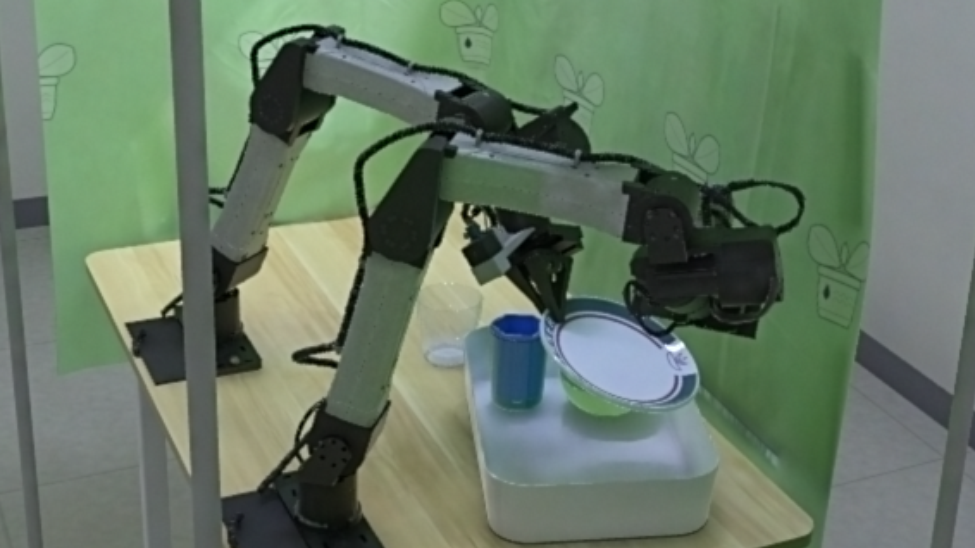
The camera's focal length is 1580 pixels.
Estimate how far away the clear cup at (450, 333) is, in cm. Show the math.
True size ≈ 11.5 cm
Edges: (450, 282), (450, 368)
Size in the image = 368 - 282 = 86 px
Distance = focal length * true size / size in the image = 1580 * 11.5 / 86 = 211.3 cm
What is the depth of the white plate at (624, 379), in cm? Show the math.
True size ≈ 18.9 cm
Edges: (544, 311), (692, 400)
Size in the image = sqrt((692 - 544)^2 + (400 - 311)^2) = 173 px
Distance = focal length * true size / size in the image = 1580 * 18.9 / 173 = 172.6 cm
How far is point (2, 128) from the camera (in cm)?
224.2
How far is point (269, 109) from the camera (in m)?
1.850
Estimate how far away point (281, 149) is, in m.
1.883
